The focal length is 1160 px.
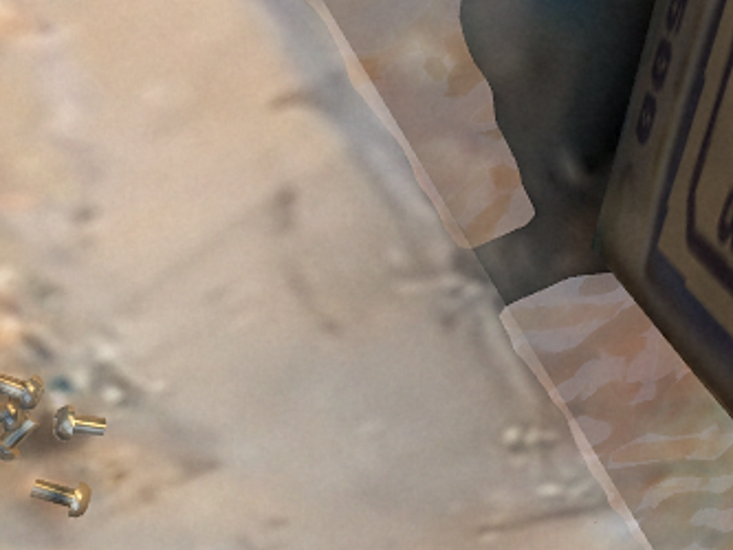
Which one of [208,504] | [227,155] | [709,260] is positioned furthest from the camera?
[208,504]

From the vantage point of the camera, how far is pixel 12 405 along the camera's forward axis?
164 mm

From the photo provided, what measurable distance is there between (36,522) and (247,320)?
0.045m

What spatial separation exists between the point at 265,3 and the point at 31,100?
0.032 m

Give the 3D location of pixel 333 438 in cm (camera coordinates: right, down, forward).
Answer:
(-0.5, 2.6, 18.3)

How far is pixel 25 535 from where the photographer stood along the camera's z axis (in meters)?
0.179

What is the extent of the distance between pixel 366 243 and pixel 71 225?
0.133 feet

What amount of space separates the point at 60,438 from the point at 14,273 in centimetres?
2.4

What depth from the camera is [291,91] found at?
161 millimetres

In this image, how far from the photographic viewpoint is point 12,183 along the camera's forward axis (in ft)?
0.522

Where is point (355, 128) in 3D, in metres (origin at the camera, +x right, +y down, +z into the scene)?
(-0.001, -0.020, 0.164)

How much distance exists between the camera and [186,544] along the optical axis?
18.5 centimetres

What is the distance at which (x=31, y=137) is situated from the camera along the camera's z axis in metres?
0.157

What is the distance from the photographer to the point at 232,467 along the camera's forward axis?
7.14 inches

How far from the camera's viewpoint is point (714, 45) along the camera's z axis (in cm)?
14.6

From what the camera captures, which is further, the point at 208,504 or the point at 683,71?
the point at 208,504

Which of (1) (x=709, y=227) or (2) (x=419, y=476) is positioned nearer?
(1) (x=709, y=227)

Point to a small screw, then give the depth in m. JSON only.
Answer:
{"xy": [80, 496], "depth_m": 0.171}
